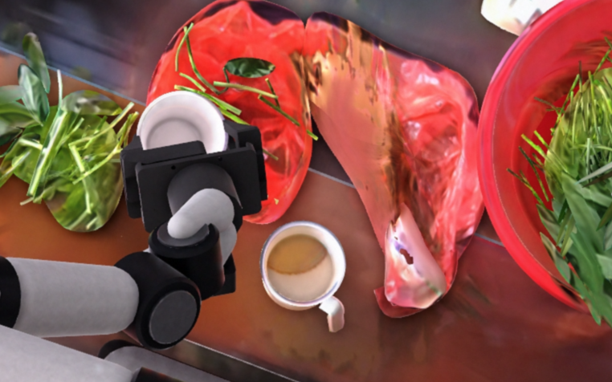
Question: How far from the cut plant stem at pixel (x=271, y=95) is the spot at pixel (x=554, y=265)? Measure in cm.
Answer: approximately 31 cm

Question: what is distance of the white mug at pixel (x=291, y=276) to the camera
Measure in cm.
Answer: approximately 219 cm

Question: Tell me the distance from the camera to the greens at pixel (x=596, y=114). Measure in cm.
Answer: approximately 219 cm

Question: distance from camera to the leftover leaf at pixel (x=249, y=67)? Measure in cm.
Answer: approximately 221 cm

